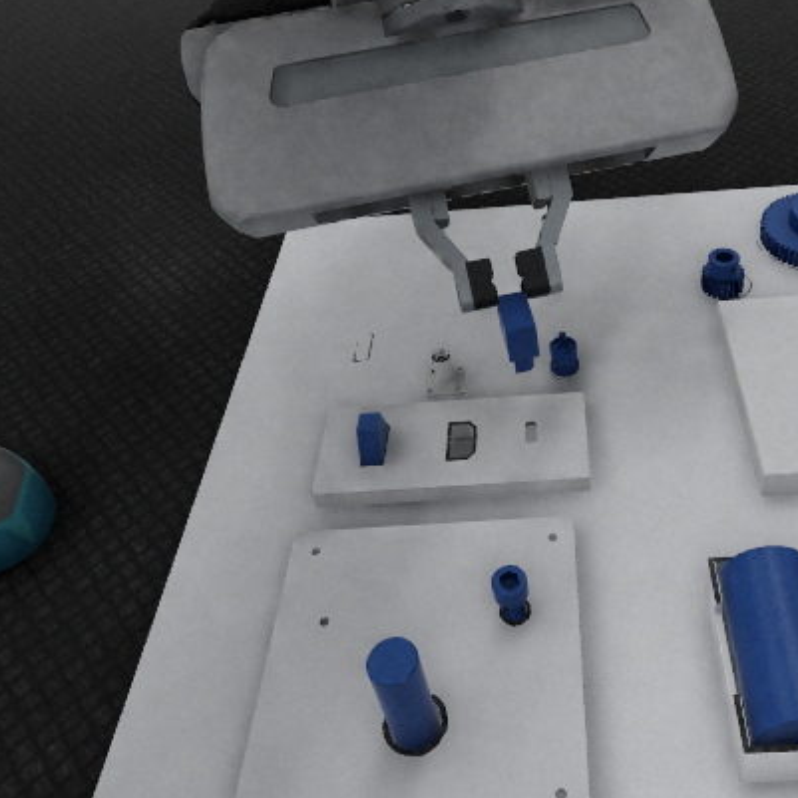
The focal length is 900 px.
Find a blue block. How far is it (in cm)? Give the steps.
Location: (518, 321)
Edges: (509, 294), (529, 370)
Span in pixels = sqrt((529 - 509)^2 + (370 - 294)^2) = 79 px
Actual span ≈ 3.0 cm
Distance = focal length * actual span / span in pixels = 900 * 3.0 / 79 = 34.2 cm
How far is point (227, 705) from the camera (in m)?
0.304
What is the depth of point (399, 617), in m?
0.315
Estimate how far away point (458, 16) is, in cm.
33.1
